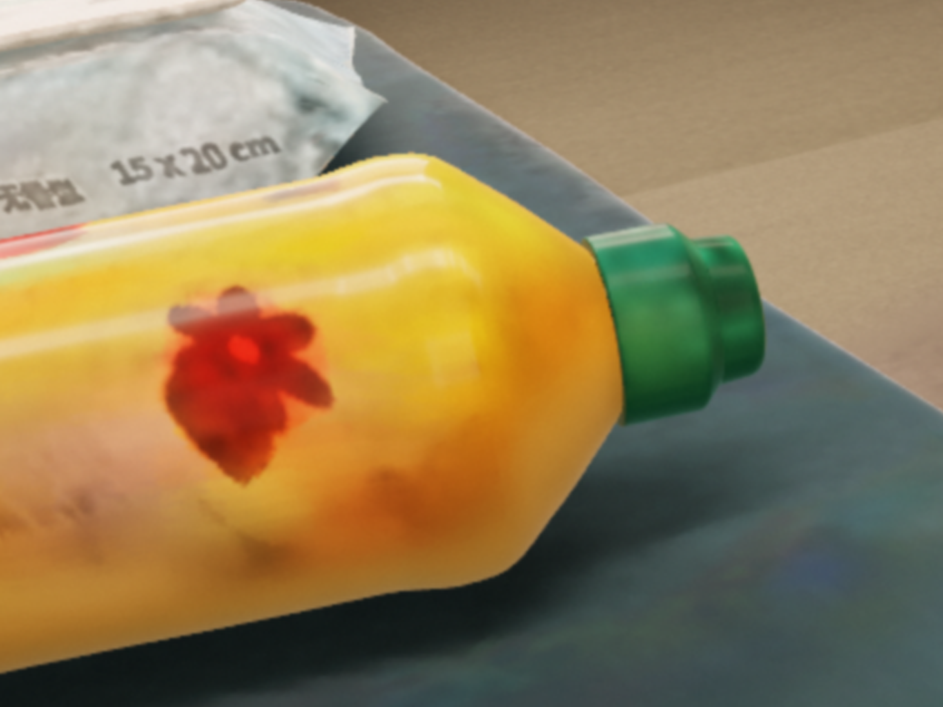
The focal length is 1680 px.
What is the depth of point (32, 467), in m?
0.204
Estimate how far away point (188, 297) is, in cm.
21.3
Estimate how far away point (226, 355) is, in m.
0.210
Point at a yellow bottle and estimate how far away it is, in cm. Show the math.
Position in the image: (65, 384)
Endpoints: (209, 198), (290, 612)
Apparent size = √((290 − 209)² + (612 − 198)²) = 422 px
True size ≈ 5.6 cm
Distance = focal length × true size / apparent size = 1680 × 5.6 / 422 = 22.3 cm
